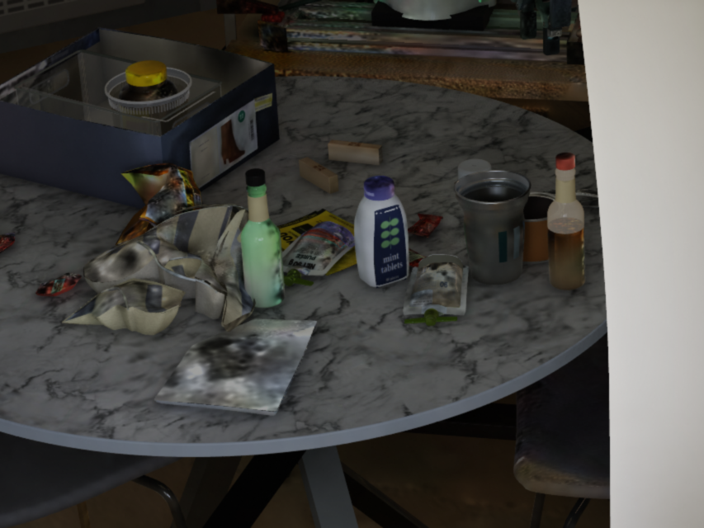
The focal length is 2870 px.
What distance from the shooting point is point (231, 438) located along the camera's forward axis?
3.300m

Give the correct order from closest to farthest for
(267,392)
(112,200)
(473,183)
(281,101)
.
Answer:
1. (267,392)
2. (473,183)
3. (112,200)
4. (281,101)

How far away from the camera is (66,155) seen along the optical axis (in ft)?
12.739

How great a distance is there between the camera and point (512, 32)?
169.02 inches

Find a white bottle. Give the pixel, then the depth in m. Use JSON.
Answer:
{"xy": [381, 248], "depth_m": 3.582}

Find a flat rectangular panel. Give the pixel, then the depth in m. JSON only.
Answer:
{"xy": [271, 363], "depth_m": 3.417}

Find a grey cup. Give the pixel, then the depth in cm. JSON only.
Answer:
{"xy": [498, 263], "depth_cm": 357.6}

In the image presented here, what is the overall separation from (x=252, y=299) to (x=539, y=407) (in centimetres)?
52.2

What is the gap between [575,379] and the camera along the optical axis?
155.41 inches

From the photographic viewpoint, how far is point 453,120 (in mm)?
4044

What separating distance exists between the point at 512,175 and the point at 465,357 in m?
0.285

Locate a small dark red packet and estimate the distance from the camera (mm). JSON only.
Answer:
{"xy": [9, 239], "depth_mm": 3772}

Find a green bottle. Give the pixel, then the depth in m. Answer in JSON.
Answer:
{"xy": [262, 280], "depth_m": 3.555}

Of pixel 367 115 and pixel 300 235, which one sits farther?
pixel 367 115

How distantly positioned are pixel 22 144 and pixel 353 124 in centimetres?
47.2

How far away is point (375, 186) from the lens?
3556mm

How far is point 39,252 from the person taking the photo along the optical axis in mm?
3754

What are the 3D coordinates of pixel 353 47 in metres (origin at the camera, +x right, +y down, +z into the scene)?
(0.003, -0.328, 4.337)

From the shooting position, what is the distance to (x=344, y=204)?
3827 mm

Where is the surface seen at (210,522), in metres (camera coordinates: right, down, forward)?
(-0.192, 0.349, 3.870)

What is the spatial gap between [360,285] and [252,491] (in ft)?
1.221

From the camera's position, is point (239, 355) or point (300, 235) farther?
point (300, 235)
